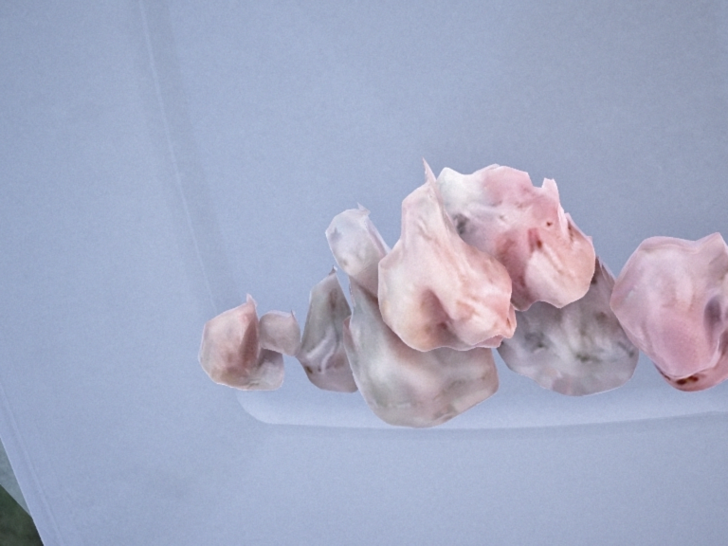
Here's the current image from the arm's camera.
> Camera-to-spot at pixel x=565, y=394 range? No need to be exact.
7in
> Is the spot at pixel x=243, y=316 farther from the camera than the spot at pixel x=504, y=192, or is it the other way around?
The spot at pixel x=243, y=316
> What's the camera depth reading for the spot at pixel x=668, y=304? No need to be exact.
6in
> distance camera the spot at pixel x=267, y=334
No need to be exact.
8in
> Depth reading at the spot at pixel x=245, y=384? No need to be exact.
8in
